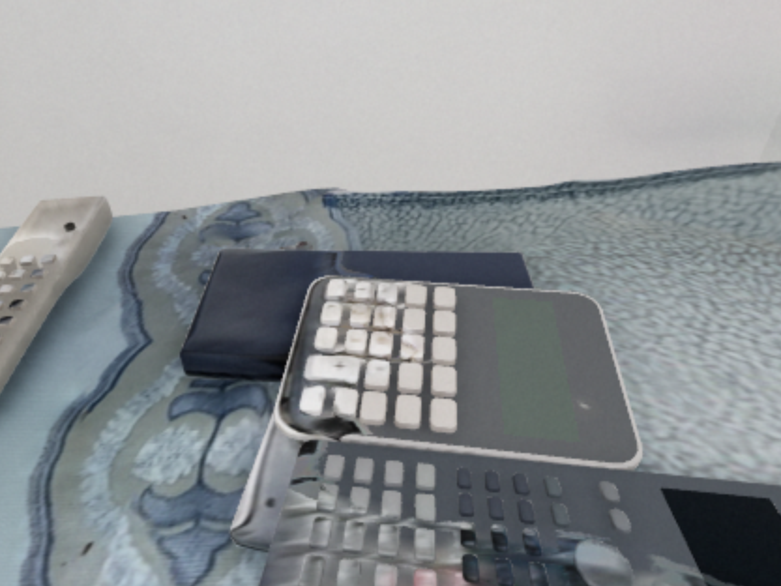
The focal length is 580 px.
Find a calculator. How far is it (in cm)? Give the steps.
Location: (426, 382)
Edges: (290, 353), (623, 383)
Size in pixels = √((623 - 290)² + (383 - 353)²) = 334 px
Physical size ≈ 11.7 cm
Distance = focal length · physical size / size in pixels = 580 · 11.7 / 334 = 20.3 cm
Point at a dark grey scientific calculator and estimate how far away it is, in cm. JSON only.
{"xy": [461, 553], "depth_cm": 14.8}
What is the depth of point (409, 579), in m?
0.141
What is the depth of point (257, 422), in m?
0.221
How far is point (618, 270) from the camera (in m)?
0.283
